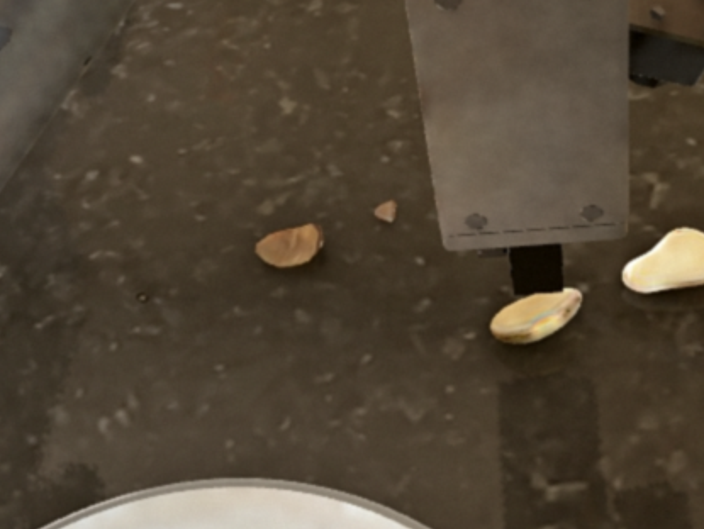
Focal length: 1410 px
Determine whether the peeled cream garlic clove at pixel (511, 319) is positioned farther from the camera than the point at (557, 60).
Yes

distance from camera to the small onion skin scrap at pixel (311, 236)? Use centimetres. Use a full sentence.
The camera is separated from the small onion skin scrap at pixel (311, 236) by 52.7 cm.

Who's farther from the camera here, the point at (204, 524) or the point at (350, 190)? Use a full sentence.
Depth comparison of the point at (204, 524) and the point at (350, 190): the farther is the point at (350, 190).

